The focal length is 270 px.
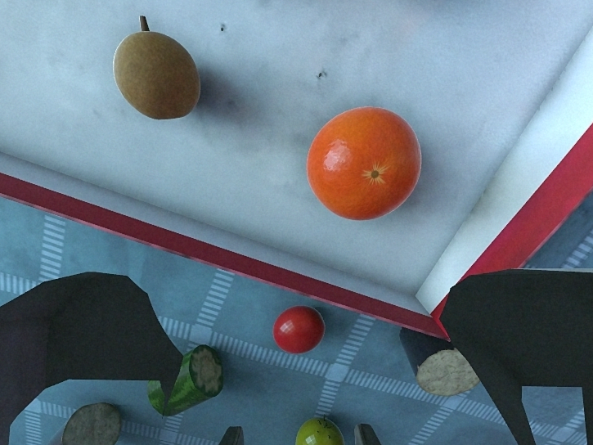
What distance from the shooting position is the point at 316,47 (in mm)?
111

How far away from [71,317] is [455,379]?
169 mm

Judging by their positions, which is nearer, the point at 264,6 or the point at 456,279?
the point at 264,6

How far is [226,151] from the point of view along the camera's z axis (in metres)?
0.126

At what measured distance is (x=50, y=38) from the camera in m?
0.111

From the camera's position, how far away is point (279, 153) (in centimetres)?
12.6

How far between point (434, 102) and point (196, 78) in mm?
98

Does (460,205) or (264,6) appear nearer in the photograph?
(264,6)

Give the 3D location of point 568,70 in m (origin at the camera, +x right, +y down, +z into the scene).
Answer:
(0.112, -0.062, 0.112)

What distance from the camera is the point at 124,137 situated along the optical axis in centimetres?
12.4

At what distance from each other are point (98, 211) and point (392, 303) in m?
0.140

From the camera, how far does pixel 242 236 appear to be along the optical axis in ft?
0.458

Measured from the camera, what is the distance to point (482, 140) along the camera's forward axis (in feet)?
0.404

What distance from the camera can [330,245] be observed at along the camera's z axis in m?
0.142

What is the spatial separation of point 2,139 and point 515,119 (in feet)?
0.755

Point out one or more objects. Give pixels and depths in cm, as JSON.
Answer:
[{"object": "red cherry tomato", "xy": [291, 326], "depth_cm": 13.8}, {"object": "yellowish brown fruit", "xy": [158, 63], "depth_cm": 8.8}, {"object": "orange tangerine", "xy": [370, 165], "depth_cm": 9.1}]

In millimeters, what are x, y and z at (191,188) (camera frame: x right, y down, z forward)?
(-51, -16, 132)
